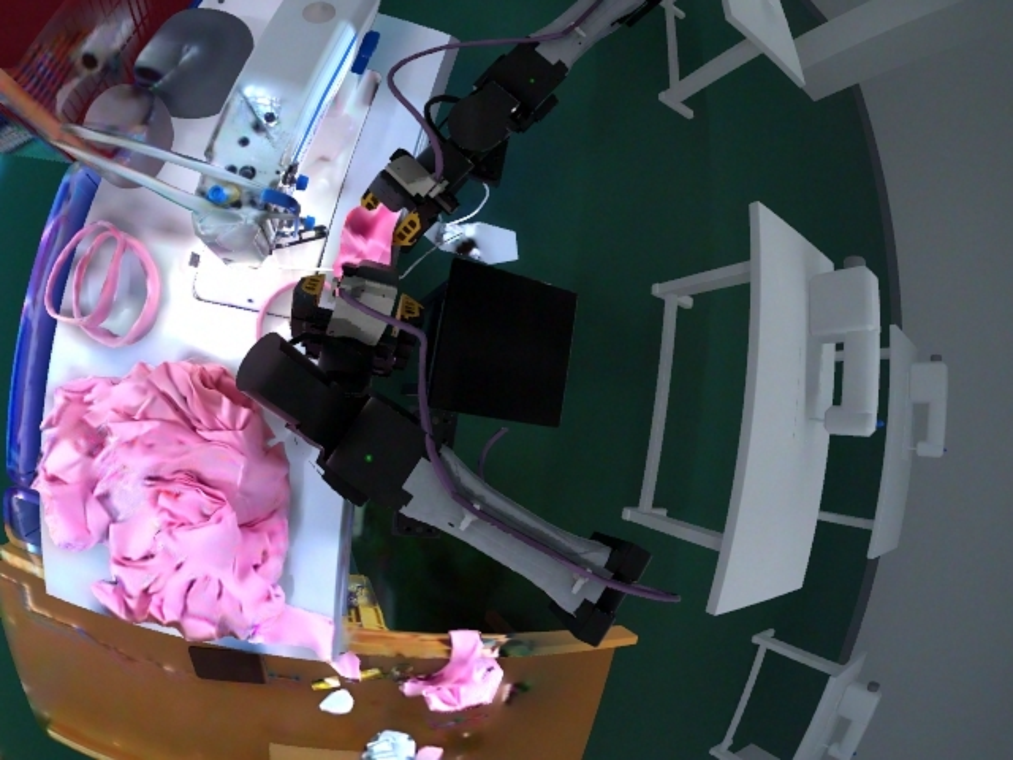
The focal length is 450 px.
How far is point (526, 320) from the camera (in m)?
1.12
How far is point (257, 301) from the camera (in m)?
0.60
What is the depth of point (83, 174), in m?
0.51
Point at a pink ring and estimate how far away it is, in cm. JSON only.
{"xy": [98, 317], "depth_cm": 45.0}
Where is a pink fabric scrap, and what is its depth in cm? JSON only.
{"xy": [287, 629], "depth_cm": 59.4}
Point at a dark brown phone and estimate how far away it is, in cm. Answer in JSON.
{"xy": [227, 667], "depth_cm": 61.3}
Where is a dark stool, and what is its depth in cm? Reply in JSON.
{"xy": [491, 334], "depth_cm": 108.3}
